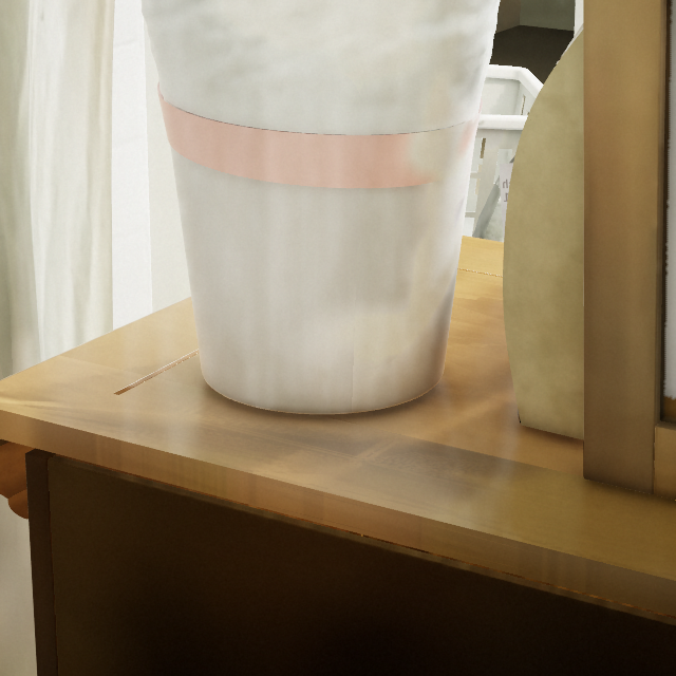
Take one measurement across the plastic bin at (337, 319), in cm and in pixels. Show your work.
True size ≈ 16.6 cm
Edges: (189, 280), (456, 277)
Size in the image = √((456 − 189)² + (280 − 277)²) = 267 px
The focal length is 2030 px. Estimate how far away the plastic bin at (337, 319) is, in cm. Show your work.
Distance from the camera = focal length × true size ÷ size in the image = 2030 × 16.6 ÷ 267 = 126.2 cm
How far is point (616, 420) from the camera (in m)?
1.135
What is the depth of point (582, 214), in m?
1.152
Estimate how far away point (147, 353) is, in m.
1.366
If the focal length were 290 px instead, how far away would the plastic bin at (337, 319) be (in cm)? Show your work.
Distance from the camera = focal length × true size ÷ size in the image = 290 × 16.6 ÷ 267 = 18.0 cm
